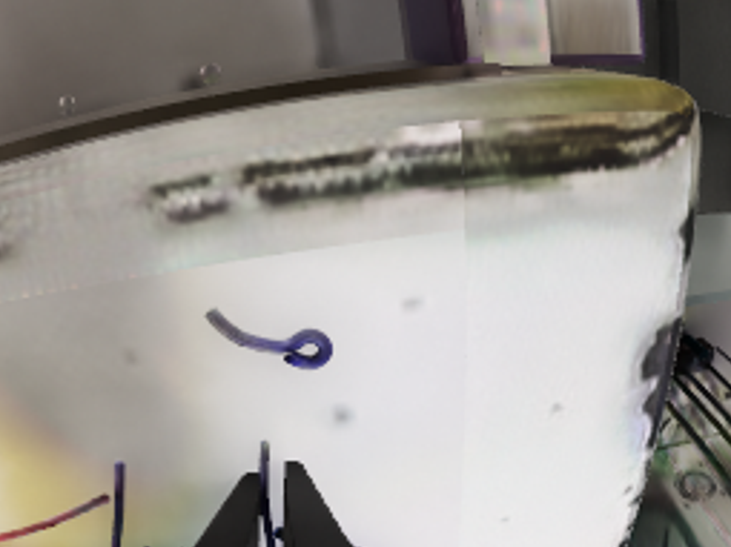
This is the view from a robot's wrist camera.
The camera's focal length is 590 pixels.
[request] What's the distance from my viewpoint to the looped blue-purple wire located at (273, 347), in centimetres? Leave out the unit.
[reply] 9.3
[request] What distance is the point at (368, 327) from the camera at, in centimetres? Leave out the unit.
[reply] 9.7
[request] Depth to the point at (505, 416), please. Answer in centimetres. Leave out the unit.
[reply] 10.7
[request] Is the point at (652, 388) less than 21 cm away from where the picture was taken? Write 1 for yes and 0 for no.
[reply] 1
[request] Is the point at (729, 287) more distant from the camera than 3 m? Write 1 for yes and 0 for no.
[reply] 0
